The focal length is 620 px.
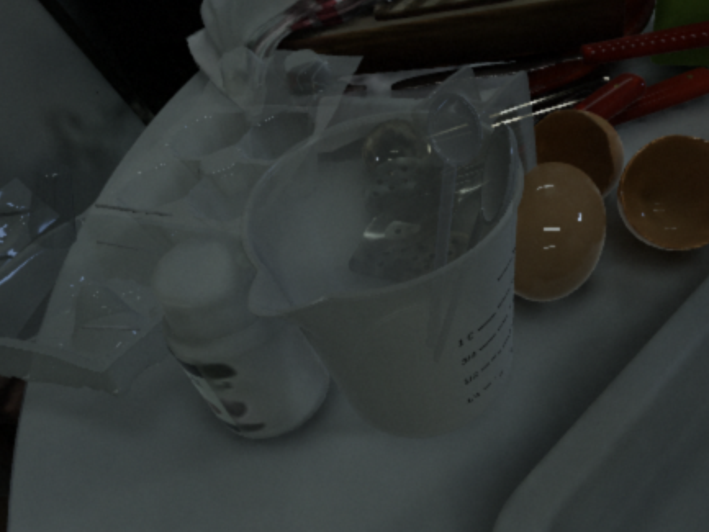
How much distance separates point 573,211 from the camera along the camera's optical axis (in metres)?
0.22

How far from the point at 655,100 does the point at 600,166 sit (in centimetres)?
5.9

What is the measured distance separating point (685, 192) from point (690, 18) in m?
0.13

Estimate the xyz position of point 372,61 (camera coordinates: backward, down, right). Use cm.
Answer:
(-36.1, -12.0, 1.1)

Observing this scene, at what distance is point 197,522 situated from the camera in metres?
0.22

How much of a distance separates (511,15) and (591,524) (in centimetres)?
26.8

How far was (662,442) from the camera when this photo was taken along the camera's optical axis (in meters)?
0.18

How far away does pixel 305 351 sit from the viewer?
218 mm

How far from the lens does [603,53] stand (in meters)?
0.31

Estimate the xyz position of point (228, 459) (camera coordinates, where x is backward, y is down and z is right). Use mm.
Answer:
(-232, 71, -46)

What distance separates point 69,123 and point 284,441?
27.75 inches

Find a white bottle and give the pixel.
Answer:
(248, 395)

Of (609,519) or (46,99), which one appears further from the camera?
(46,99)

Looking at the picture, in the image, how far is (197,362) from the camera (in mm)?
201

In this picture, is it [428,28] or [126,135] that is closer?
[428,28]

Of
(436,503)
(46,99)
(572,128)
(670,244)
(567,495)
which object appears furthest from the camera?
(46,99)

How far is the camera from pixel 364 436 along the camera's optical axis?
224mm

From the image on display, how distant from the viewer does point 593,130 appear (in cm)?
27.8
